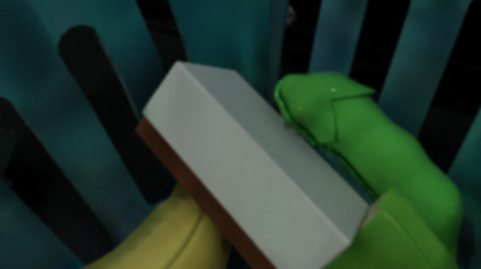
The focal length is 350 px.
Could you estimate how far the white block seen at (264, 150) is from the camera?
The range from the camera to the white block seen at (264, 150) is 96 millimeters.

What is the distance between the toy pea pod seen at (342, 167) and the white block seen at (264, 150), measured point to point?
The direct distance between the toy pea pod seen at (342, 167) and the white block seen at (264, 150) works out to 45 millimeters.

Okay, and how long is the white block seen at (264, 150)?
Measured end to end, the white block seen at (264, 150) is approximately 69 millimeters.

